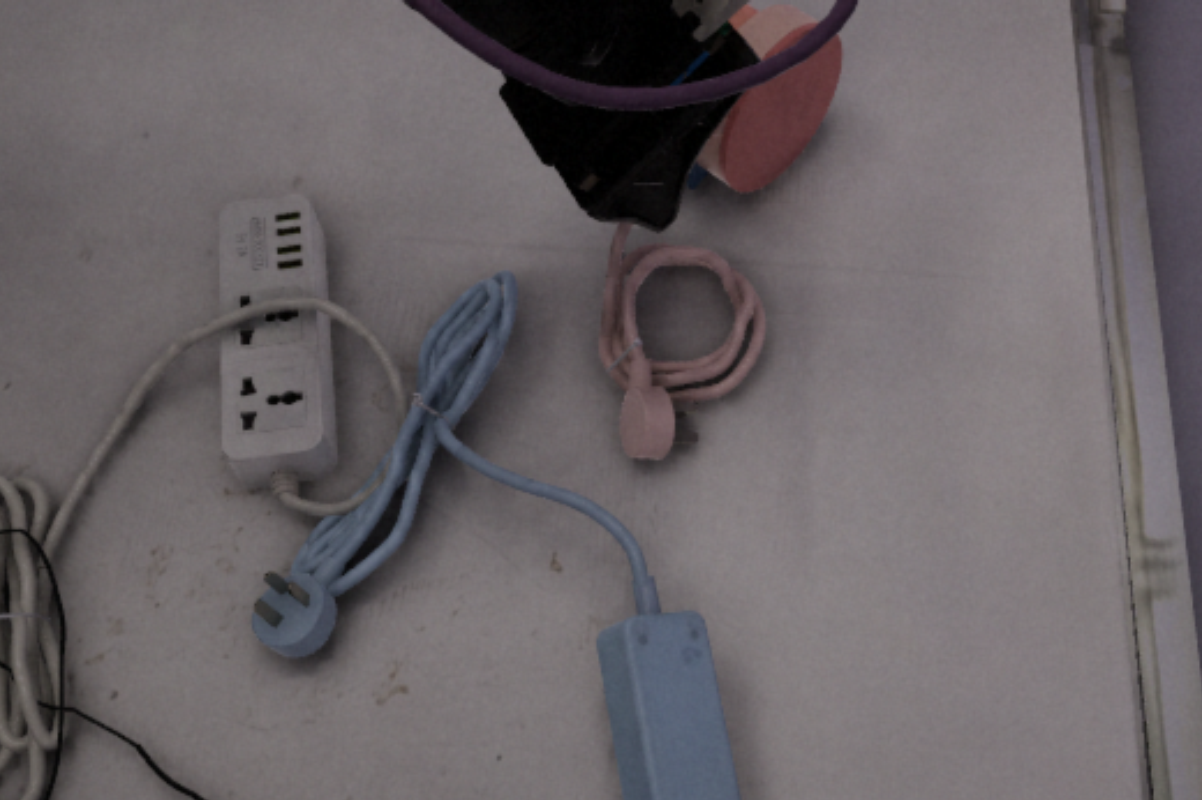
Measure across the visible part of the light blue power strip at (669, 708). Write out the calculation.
Actual size ≈ 4.9 cm
Edge pixels: (610, 719), (720, 699)
Size in pixels = √((720 − 610)² + (719 − 699)²) = 112 px
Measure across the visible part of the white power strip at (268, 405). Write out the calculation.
Actual size ≈ 5.4 cm
Edge pixels: (222, 407), (335, 404)
Size in pixels = √((335 − 222)² + (407 − 404)²) = 113 px
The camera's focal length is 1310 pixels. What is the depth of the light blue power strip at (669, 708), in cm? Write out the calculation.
Depth = focal length × actual size ÷ size in pixels = 1310 × 4.9 ÷ 112 = 57.3 cm
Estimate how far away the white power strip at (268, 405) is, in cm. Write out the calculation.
Depth = focal length × actual size ÷ size in pixels = 1310 × 5.4 ÷ 113 = 62.6 cm
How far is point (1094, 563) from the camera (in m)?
0.66
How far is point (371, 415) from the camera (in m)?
0.68
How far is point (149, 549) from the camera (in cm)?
64.4
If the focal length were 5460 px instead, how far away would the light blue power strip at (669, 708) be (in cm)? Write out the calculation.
Depth = focal length × actual size ÷ size in pixels = 5460 × 4.9 ÷ 112 = 238.9 cm
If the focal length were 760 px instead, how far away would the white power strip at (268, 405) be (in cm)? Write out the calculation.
Depth = focal length × actual size ÷ size in pixels = 760 × 5.4 ÷ 113 = 36.3 cm
